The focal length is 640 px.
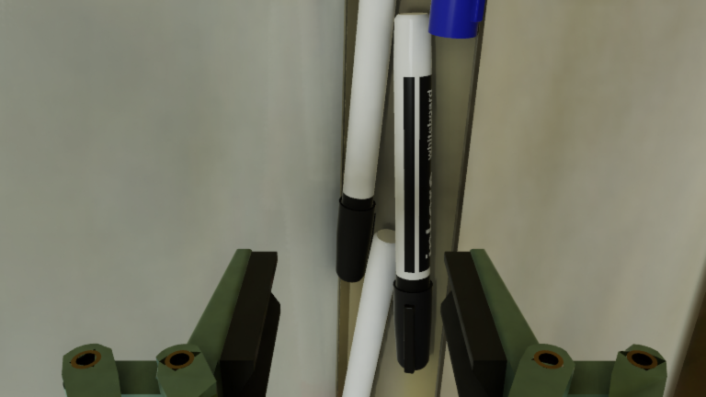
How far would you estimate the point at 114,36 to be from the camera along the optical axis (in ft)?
0.577

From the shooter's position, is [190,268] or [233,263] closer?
[233,263]

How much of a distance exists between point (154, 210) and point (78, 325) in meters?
0.042

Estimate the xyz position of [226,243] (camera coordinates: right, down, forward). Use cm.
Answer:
(-4.6, 1.6, 22.9)

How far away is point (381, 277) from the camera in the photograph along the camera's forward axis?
253mm

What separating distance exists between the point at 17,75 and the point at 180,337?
10.7cm

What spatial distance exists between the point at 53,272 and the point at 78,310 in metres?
0.016

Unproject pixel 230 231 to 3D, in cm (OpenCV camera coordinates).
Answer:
(-4.4, 1.2, 22.8)

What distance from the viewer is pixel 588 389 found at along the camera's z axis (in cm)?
13.1

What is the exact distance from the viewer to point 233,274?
173 millimetres

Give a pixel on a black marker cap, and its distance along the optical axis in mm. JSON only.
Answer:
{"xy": [415, 352], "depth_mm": 250}

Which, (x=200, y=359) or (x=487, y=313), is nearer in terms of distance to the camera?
(x=200, y=359)

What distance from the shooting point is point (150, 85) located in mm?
188

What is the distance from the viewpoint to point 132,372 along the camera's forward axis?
0.136 meters

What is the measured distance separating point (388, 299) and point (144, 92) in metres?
0.128

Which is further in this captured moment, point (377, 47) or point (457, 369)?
point (377, 47)

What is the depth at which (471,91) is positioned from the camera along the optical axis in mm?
211

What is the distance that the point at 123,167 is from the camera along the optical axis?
190 mm
